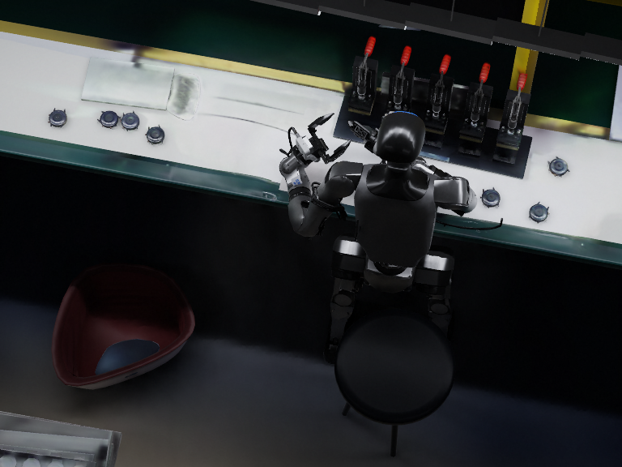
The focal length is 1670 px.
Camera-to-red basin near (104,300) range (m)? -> The camera is 5.18 meters from the red basin near (104,300).
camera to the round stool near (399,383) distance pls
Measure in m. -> Looks like 4.64 meters.
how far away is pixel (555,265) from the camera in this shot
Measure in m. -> Roughly 5.23 meters.
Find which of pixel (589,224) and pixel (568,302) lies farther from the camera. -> Pixel (568,302), I'd say.
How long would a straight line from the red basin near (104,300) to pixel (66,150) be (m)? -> I'd say 0.76 meters.
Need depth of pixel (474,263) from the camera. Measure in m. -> It's 5.23 meters away.
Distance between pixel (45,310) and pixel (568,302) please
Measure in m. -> It comes to 1.62 meters.
